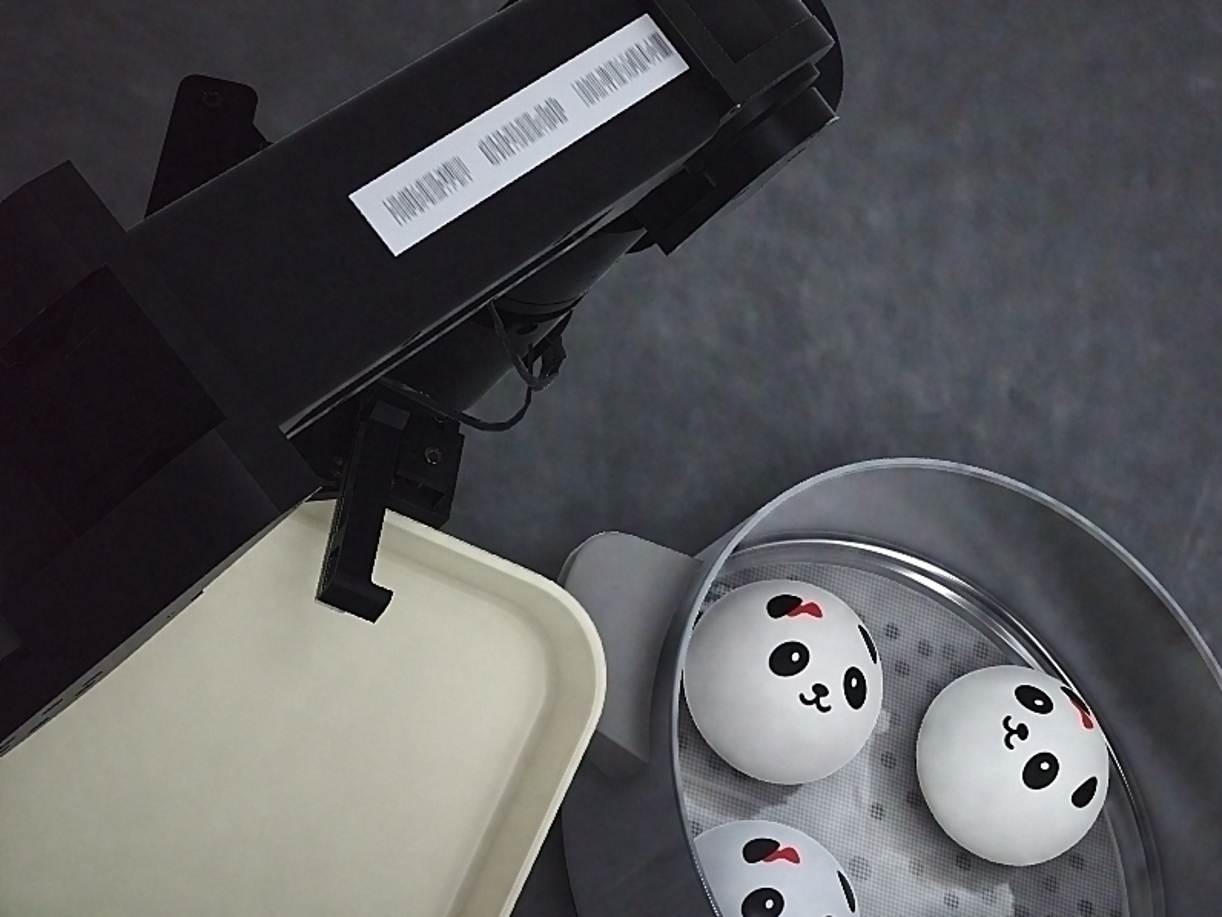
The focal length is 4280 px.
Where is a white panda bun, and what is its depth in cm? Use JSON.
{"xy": [759, 678], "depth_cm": 141.0}
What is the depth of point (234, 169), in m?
0.914
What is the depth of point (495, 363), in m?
1.151
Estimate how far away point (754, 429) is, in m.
1.508
